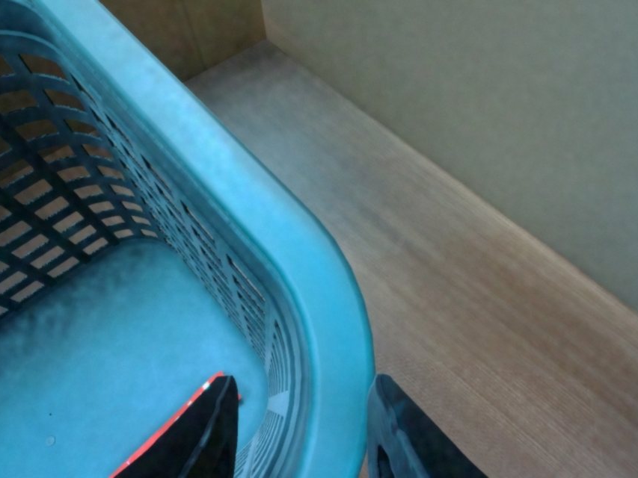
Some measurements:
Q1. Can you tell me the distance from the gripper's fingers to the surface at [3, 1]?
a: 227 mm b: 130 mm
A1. a: 227 mm

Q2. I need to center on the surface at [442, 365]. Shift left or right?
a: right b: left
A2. a: right

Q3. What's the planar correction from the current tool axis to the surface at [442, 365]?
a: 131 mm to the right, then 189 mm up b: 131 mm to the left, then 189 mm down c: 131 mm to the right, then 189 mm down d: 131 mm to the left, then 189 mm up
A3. c: 131 mm to the right, then 189 mm down

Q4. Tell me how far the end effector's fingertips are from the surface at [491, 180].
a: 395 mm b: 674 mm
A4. a: 395 mm

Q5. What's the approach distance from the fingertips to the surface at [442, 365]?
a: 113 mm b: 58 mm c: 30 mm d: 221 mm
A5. d: 221 mm

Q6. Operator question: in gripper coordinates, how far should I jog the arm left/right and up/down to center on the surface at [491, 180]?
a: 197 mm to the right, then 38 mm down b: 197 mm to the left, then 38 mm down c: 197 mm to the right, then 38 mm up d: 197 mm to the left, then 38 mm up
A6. a: 197 mm to the right, then 38 mm down

